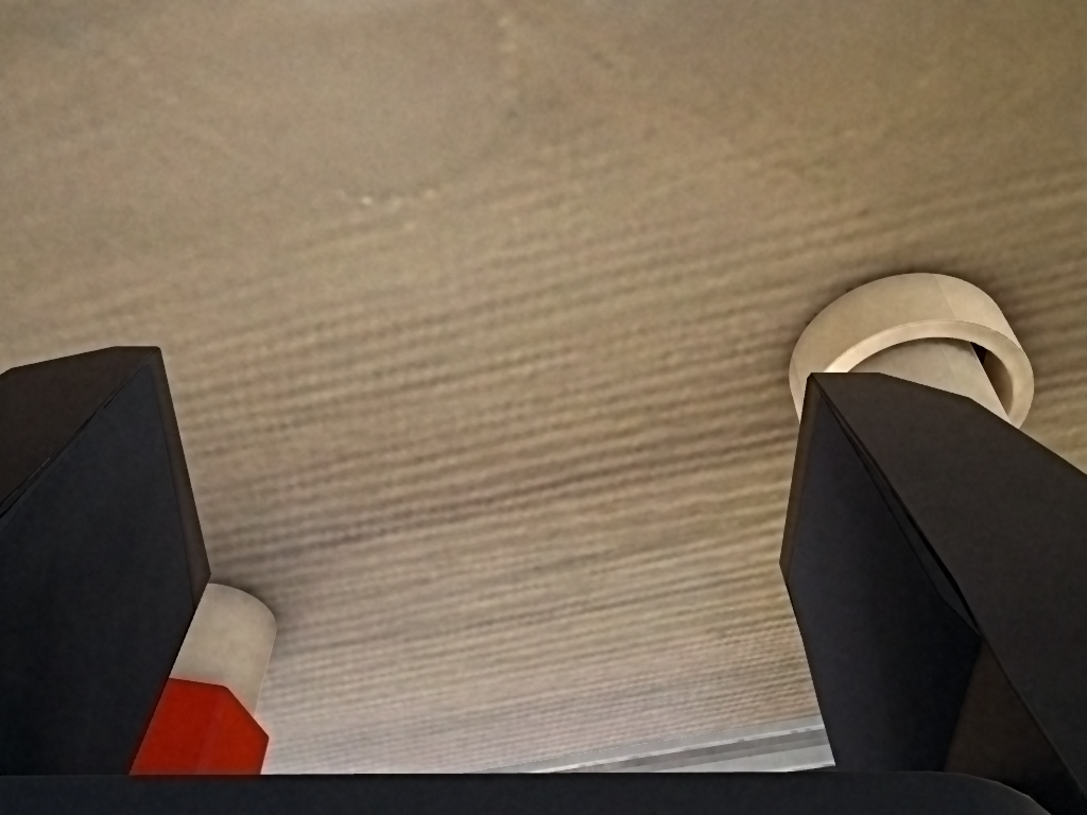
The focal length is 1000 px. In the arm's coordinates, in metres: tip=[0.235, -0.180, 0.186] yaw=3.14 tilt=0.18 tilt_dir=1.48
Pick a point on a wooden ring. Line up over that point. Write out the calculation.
Wooden ring: pixel (936, 302)
Going straight down, the gripper lands at: (527, 51)
Offset right in the image ≈ 0.074 m
Offset up in the image ≈ -0.041 m
Image right, in the arm's axes = (cos(yaw), sin(yaw)) = (cos(3.14), sin(3.14)) = (-1.000, 0.002)
Image up, in the arm's axes = (-sin(yaw), cos(yaw)) = (-0.002, -1.000)
Move = offset right × image right + offset up × image up = 0.074 × (-1.000, 0.002) + (-0.041) × (-0.002, -1.000) = (-0.074, 0.041) m
Goal = tip + move = (0.235, -0.180) + (-0.074, 0.041) = (0.161, -0.139) m
Distance to move = √((-0.074)² + 0.041²) = 0.085 m
Lined up already (within 0.02 m)? 0.085 ≥ 0.02, so no
